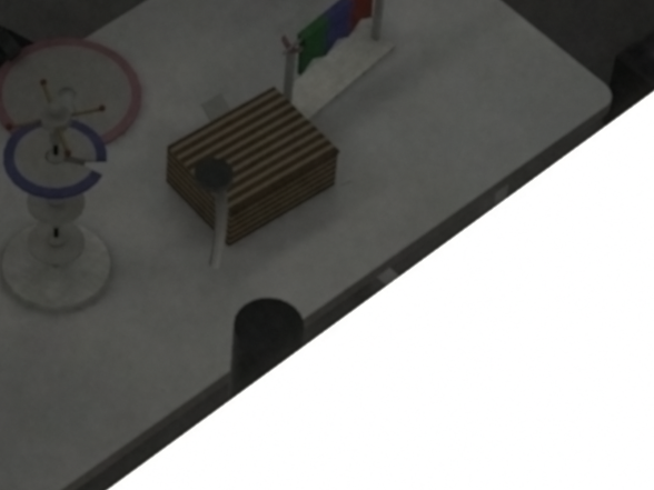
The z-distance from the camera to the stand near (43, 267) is 4.40 metres.
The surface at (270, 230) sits 4.48 metres from the camera.
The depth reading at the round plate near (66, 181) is 4.19 metres.
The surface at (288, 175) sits 4.44 metres from the camera.
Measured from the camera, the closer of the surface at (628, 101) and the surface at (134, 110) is the surface at (134, 110).
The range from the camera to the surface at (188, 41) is 4.70 metres.
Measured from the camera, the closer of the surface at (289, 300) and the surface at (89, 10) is the surface at (289, 300).
